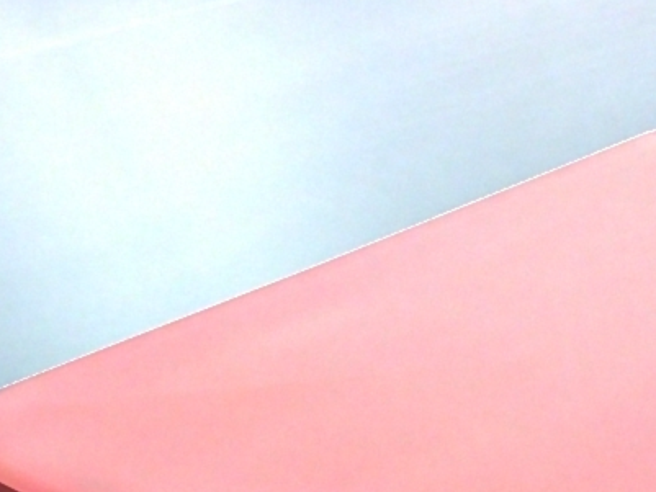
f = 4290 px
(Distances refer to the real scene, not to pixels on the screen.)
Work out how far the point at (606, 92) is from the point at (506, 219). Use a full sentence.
Measured in 3D, the distance from the point at (606, 92) to the point at (506, 219) is 3.5 inches.
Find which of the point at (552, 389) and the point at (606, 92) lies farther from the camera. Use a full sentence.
When the point at (552, 389) and the point at (606, 92) are compared by camera distance, the farther is the point at (606, 92).
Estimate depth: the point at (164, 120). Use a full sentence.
The point at (164, 120) lies at roughly 27.1 inches from the camera.
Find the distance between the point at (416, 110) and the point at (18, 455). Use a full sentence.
The straight-line distance between the point at (416, 110) and the point at (18, 455) is 6.3 inches.
